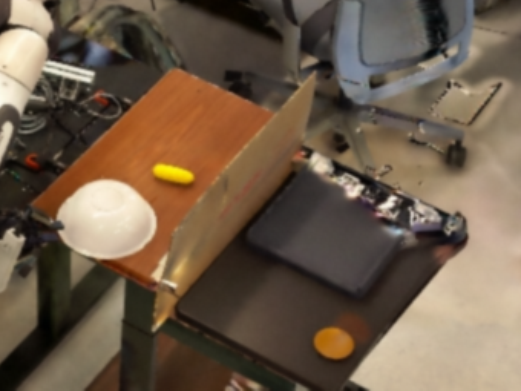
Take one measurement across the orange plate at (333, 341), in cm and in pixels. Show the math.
Real size ~ 8.0 cm
Opposite edges: (314, 343), (353, 343)
Size in the image = 353 - 314 = 39 px
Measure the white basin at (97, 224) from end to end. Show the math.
Real size ~ 17.9 cm
Opposite edges: (75, 191), (136, 252)
Size in the image = sqrt((136 - 75)**2 + (252 - 191)**2) = 86 px
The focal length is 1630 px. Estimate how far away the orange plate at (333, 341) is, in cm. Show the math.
Depth = focal length * real size / size in the image = 1630 * 8.0 / 39 = 334.4 cm
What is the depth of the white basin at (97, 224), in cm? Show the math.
Depth = focal length * real size / size in the image = 1630 * 17.9 / 86 = 339.3 cm
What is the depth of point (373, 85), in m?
4.984
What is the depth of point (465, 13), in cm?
430.7
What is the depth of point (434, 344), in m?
4.192
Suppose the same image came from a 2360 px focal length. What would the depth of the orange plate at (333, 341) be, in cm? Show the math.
Depth = focal length * real size / size in the image = 2360 * 8.0 / 39 = 484.1 cm
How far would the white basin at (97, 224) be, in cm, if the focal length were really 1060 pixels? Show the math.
Depth = focal length * real size / size in the image = 1060 * 17.9 / 86 = 220.6 cm
